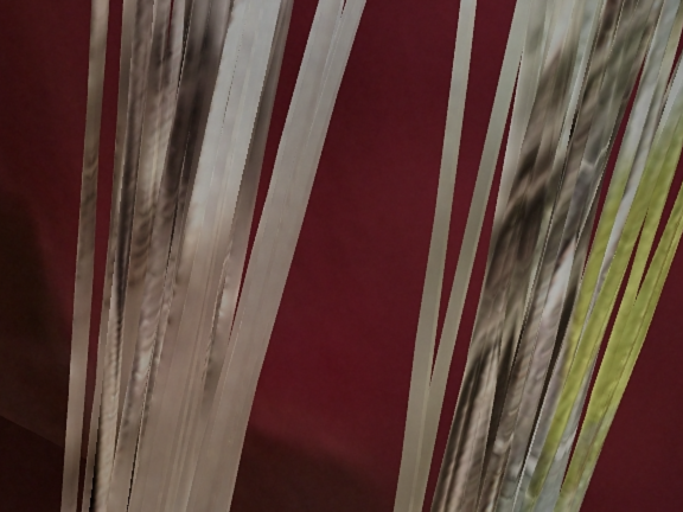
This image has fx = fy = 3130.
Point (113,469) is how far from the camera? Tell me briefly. I'd say 811 millimetres.
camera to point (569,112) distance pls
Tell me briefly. I'd say 688 millimetres.
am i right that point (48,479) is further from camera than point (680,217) Yes.
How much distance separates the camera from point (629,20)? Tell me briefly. Close to 652 millimetres.
